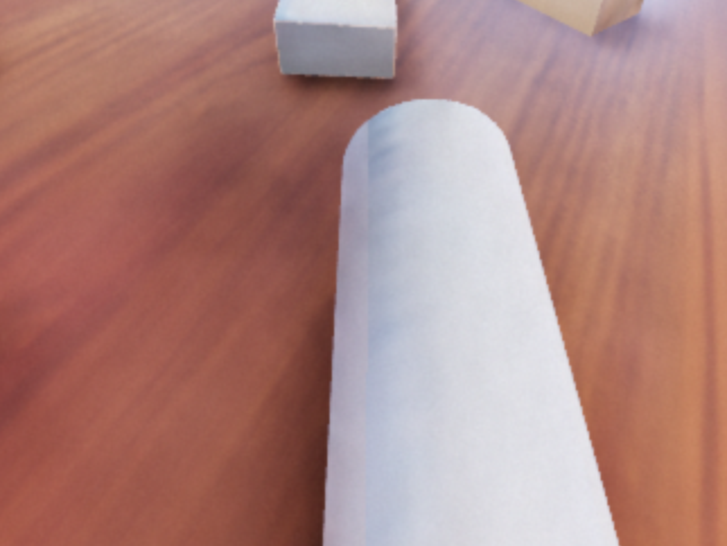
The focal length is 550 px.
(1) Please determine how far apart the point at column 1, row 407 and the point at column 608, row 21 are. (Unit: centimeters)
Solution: 17.6
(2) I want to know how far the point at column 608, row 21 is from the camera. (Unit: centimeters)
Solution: 15.9
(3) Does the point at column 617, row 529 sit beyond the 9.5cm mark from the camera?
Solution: no
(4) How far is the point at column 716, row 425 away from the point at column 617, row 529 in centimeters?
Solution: 2.5
